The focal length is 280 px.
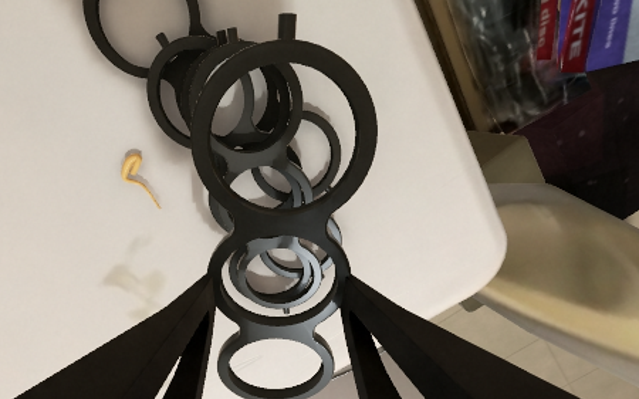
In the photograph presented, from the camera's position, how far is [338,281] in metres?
0.108

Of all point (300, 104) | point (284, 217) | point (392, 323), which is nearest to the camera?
point (392, 323)

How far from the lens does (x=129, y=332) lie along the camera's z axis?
2.18 inches

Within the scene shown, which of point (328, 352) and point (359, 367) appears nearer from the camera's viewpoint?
point (359, 367)

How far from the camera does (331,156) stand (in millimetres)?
180

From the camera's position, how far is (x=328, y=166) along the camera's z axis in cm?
18.1

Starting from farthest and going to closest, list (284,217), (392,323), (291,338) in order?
1. (291,338)
2. (284,217)
3. (392,323)

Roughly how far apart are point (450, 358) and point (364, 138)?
5.7 cm

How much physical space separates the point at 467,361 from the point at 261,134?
12.8 cm

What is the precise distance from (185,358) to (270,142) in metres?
0.106

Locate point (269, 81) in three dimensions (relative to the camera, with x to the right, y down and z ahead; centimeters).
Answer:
(-2.9, -6.3, 15.2)

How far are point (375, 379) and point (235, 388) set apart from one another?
77mm

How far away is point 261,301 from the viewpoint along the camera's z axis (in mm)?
183

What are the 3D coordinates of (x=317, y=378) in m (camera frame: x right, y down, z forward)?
(-0.002, 0.089, 0.138)

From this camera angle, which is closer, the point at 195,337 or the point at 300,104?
the point at 195,337

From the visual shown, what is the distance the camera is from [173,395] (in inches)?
2.98

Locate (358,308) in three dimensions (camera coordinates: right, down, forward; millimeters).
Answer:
(12, 36, 94)

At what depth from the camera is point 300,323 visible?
116 millimetres

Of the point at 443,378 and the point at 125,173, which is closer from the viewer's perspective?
the point at 443,378

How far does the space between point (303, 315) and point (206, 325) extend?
4.3 centimetres

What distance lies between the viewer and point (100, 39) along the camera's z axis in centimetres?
12.4

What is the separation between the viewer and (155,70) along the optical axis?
5.09 inches
